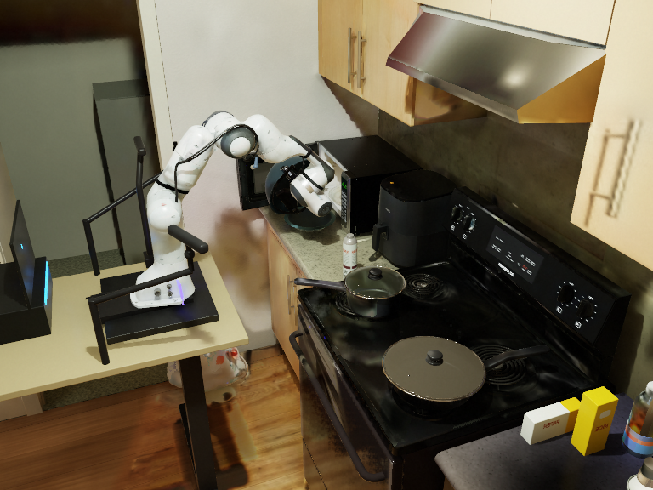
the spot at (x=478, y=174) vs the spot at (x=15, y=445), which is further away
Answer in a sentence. The spot at (x=15, y=445) is further away.
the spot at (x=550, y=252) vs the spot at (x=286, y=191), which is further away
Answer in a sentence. The spot at (x=286, y=191) is further away.
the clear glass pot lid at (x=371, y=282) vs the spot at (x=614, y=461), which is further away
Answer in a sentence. The clear glass pot lid at (x=371, y=282) is further away.
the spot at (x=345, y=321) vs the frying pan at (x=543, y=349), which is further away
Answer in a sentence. The spot at (x=345, y=321) is further away.
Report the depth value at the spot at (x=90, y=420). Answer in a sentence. Its depth is about 9.5 feet.
